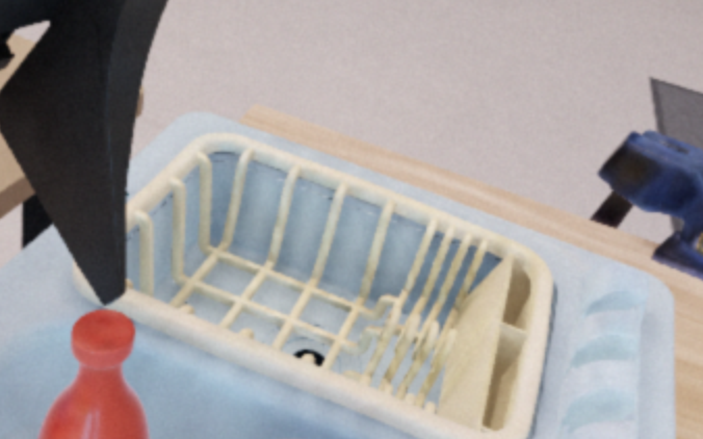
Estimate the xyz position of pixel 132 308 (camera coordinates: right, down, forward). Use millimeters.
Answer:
(-81, 32, 319)

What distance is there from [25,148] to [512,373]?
0.694 feet

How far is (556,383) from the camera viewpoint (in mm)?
344

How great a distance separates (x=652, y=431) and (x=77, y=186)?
9.17 inches

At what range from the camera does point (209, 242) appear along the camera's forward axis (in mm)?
433

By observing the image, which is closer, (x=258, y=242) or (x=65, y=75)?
(x=65, y=75)

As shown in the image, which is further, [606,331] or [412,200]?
[412,200]

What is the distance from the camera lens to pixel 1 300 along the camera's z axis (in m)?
0.317

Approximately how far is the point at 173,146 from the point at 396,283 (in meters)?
0.131

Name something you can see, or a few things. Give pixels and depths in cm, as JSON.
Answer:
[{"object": "red bottle", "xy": [73, 435], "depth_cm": 25.5}, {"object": "yellow dish rack", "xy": [477, 385], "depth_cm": 33.4}, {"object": "blue clamp", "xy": [685, 188], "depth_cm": 56.2}]

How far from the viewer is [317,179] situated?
41.6 centimetres

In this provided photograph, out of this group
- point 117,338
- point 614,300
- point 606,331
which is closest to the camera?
point 117,338

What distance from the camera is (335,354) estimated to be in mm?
395

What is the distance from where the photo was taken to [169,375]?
317 mm

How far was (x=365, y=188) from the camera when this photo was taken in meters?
0.411

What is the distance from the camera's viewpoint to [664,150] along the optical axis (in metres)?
0.567

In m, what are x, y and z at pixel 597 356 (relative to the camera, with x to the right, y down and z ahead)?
(0.100, 0.055, 0.346)

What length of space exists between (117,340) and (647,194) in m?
0.427
